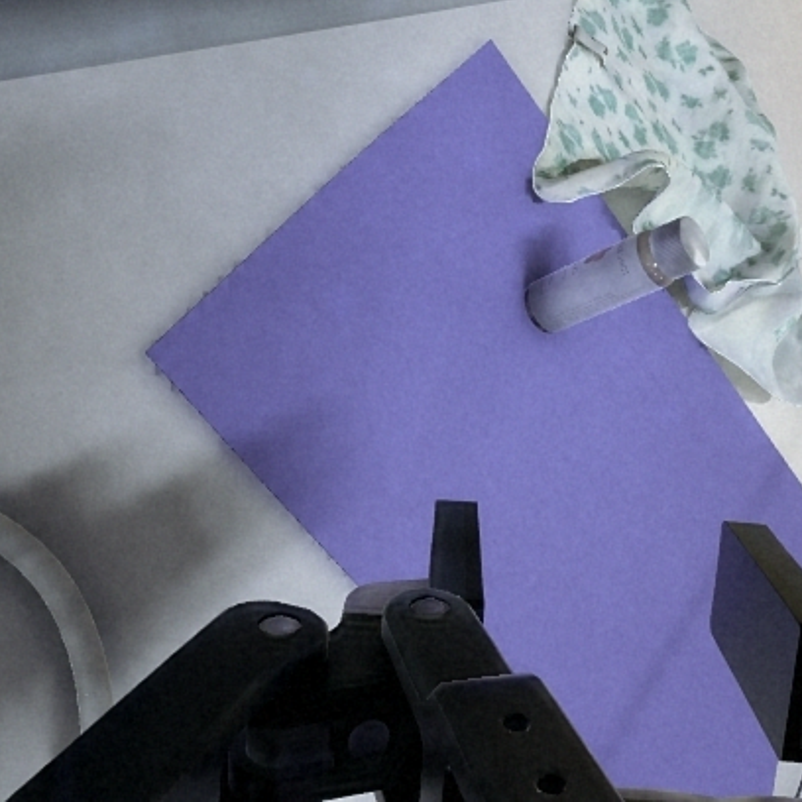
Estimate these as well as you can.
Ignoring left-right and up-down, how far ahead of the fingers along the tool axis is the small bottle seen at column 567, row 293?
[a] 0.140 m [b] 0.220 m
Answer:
b
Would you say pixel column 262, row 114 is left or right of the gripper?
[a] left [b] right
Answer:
a
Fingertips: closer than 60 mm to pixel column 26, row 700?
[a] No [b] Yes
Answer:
a
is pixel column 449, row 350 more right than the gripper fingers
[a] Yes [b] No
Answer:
b
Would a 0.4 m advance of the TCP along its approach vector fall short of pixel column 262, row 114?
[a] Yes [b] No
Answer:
b
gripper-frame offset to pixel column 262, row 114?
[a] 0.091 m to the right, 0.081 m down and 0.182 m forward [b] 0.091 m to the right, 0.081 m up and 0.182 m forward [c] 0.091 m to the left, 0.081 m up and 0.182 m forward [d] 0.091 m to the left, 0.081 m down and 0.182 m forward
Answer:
c
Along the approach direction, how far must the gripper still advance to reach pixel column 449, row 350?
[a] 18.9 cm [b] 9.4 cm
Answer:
a
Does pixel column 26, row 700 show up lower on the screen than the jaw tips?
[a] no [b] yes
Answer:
b
